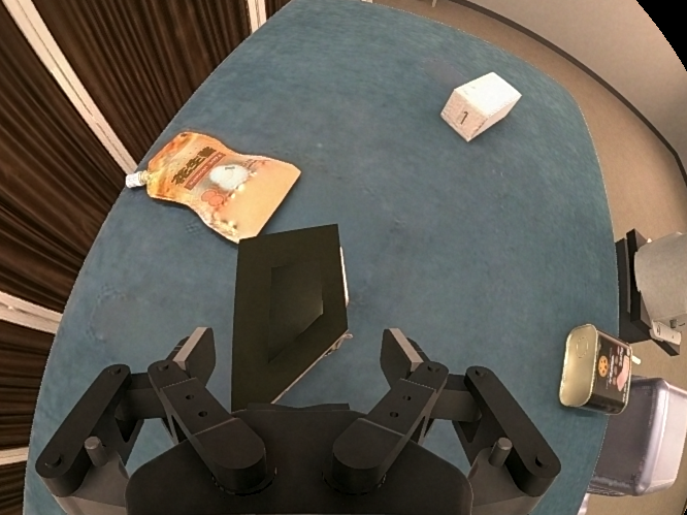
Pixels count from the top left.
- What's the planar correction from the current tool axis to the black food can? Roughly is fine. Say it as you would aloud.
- right: thirty-one centimetres, down: seven centimetres
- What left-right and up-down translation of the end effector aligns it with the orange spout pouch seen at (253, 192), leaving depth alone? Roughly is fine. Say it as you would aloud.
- left: four centimetres, up: eight centimetres
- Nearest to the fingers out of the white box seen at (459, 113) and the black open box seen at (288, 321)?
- the black open box
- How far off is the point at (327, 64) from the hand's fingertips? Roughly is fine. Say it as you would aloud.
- forty-four centimetres
